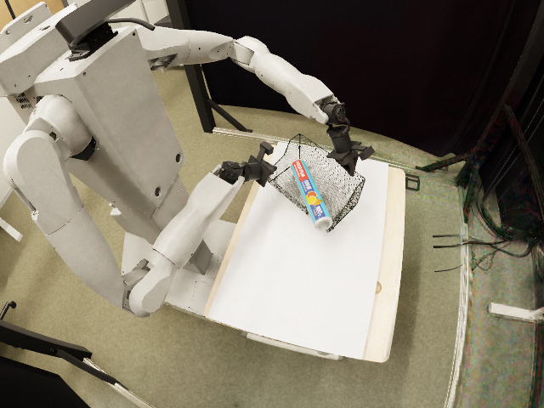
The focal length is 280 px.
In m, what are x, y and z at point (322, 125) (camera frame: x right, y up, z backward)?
(0.409, 0.636, -2.186)

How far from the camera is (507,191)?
1501 millimetres

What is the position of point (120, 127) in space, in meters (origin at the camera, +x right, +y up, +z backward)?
(-0.309, 0.155, -0.501)

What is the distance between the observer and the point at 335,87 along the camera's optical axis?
1743 mm

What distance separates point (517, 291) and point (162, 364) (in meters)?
2.219

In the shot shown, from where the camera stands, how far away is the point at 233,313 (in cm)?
83.6

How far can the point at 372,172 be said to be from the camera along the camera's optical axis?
111.0 centimetres

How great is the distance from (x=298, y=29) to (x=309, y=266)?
1365mm

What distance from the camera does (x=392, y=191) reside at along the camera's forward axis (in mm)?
1084

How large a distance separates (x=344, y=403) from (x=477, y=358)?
0.811m

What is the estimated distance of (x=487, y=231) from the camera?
5.057 ft

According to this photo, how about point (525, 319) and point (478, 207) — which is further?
point (478, 207)

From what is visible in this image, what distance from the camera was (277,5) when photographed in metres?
1.351

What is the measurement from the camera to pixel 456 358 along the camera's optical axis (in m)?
1.109

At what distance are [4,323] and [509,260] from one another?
2.866 metres

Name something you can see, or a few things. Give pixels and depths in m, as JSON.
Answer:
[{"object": "black wire mesh basket", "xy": [329, 229], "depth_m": 0.908}]
